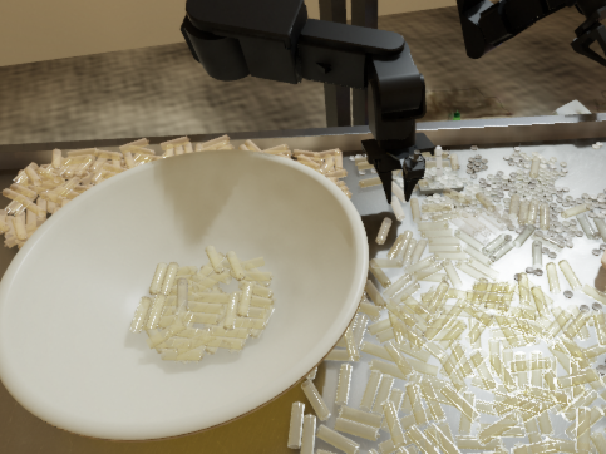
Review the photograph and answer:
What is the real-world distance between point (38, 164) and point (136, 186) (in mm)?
360

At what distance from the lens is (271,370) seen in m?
0.489

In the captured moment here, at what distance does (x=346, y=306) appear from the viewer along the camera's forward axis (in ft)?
1.629

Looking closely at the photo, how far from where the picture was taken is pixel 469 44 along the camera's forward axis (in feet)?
3.829

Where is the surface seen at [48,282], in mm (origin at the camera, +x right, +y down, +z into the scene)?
(-319, 72, 610)

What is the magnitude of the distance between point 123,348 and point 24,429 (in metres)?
0.138

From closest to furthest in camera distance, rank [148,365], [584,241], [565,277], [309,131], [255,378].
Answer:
1. [255,378]
2. [148,365]
3. [565,277]
4. [584,241]
5. [309,131]

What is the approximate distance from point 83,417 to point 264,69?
20.53 inches

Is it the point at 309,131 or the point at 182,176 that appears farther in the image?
the point at 309,131

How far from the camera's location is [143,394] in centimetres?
51.2

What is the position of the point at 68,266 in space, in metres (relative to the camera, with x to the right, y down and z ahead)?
(-0.308, 0.054, 0.638)

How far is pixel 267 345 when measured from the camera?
58.0 cm

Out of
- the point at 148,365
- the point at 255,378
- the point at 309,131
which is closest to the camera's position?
the point at 255,378

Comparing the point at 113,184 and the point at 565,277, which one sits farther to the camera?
the point at 113,184

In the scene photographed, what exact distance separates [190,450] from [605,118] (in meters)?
0.903

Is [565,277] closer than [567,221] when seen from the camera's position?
Yes

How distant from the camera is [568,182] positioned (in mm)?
774

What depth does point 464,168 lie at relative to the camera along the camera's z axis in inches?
32.64

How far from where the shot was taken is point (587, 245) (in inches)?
26.36

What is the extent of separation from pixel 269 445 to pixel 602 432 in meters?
0.381

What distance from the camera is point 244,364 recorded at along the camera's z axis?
0.562 meters

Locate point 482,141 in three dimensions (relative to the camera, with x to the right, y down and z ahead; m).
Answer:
(0.353, -0.168, 0.874)

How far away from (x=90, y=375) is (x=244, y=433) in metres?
0.183
